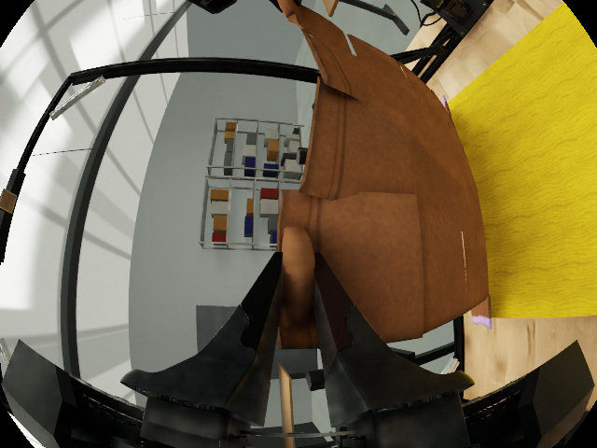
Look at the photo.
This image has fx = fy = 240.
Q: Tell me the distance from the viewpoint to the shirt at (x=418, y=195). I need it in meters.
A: 0.134 m.
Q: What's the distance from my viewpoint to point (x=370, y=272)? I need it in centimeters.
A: 10.9 cm or so.
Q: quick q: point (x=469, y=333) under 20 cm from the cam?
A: No.
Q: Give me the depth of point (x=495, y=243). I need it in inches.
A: It's roughly 11.6 in from the lens.
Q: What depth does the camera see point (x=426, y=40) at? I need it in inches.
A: Roughly 20.1 in.
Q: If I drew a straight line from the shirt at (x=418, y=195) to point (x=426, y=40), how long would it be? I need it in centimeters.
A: It comes to 74.2 cm.
